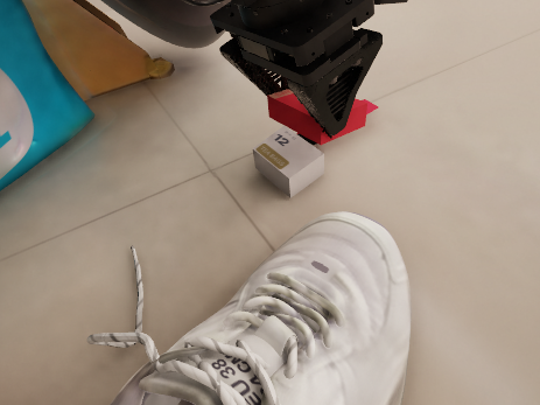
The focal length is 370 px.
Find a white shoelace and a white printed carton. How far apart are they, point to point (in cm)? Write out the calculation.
White shoelace: pixel (106, 339), depth ≈ 18.1 cm
White printed carton: pixel (286, 162), depth ≈ 33.6 cm
Gap across the image ≈ 14.0 cm
Depth gap = 33.6 - 18.1 = 15.5 cm
Distance = √(gap across the image² + depth gap²) = √(14.0² + 15.5²) = 20.9 cm
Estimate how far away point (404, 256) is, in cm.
27.3
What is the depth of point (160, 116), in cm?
49.1
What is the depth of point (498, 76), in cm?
44.9
